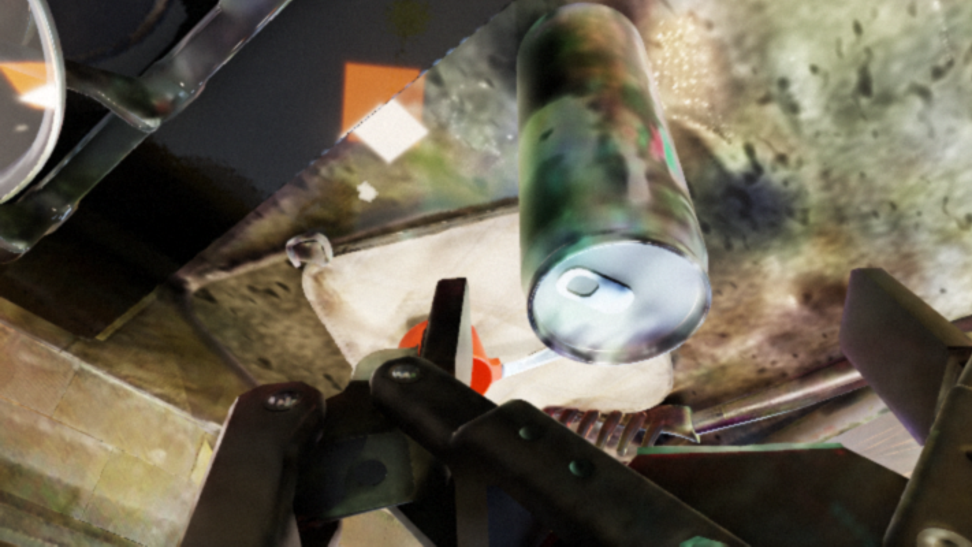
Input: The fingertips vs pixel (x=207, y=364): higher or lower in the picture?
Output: higher
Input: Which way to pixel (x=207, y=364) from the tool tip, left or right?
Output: left
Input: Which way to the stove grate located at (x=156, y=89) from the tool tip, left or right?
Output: left
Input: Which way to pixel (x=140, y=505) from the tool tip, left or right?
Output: left
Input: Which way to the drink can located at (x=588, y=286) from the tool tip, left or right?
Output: left
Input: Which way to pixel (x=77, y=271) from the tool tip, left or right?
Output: left
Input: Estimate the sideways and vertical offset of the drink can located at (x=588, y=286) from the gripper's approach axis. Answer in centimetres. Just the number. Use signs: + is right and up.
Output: [-1.1, -1.4]
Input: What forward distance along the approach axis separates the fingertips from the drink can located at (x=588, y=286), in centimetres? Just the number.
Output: 2.8
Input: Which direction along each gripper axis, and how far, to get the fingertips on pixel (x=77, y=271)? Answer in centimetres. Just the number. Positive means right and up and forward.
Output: [-27.7, -8.8, 20.9]
